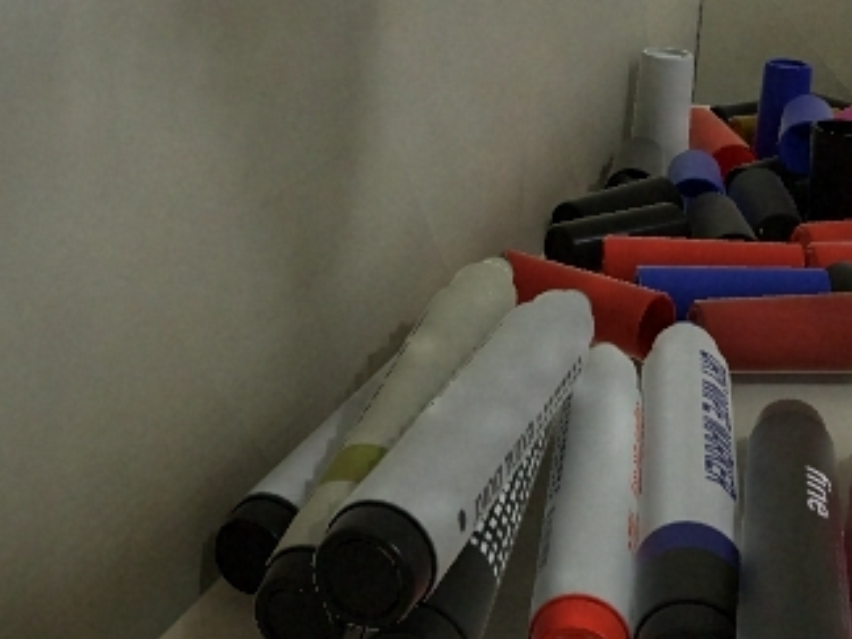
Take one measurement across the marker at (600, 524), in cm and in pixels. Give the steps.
Physical span ~ 1.5 cm
Edge pixels: (544, 521), (635, 527)
Span in pixels = sqrt((635 - 544)**2 + (527 - 521)**2) = 91 px
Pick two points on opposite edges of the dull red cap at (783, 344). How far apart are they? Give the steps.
Physical span ~ 1.7 cm
Edge pixels: (783, 295), (783, 373)
Span in pixels = 373 - 295 = 78 px
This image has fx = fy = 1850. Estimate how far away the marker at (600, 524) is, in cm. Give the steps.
Depth = focal length * physical span / span in pixels = 1850 * 1.5 / 91 = 30.5 cm
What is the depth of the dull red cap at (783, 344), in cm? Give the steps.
Depth = focal length * physical span / span in pixels = 1850 * 1.7 / 78 = 40.3 cm
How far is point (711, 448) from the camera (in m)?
0.33
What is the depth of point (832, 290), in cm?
43.5
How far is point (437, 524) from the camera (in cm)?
27.0
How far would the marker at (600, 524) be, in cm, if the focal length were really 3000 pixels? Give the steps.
Depth = focal length * physical span / span in pixels = 3000 * 1.5 / 91 = 49.5 cm
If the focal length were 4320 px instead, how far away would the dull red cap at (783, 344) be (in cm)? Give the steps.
Depth = focal length * physical span / span in pixels = 4320 * 1.7 / 78 = 94.2 cm
